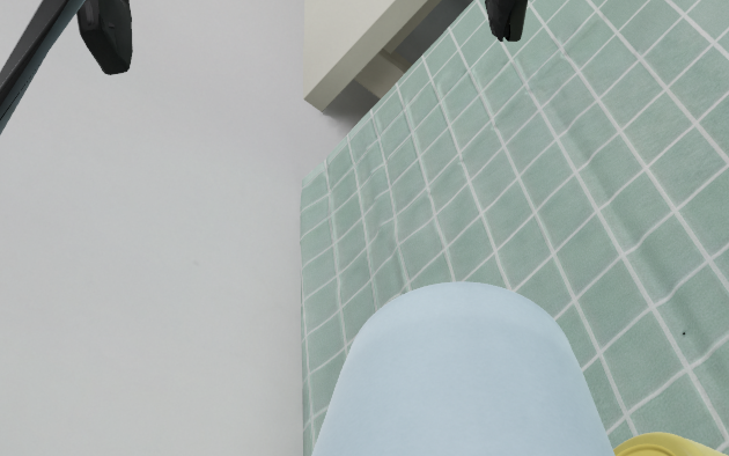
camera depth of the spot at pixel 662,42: 22.2 in.
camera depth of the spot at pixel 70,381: 22.0 in.
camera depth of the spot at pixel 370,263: 28.8 in.
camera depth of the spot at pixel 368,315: 27.1 in.
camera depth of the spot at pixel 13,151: 26.3 in.
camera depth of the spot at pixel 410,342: 7.2 in.
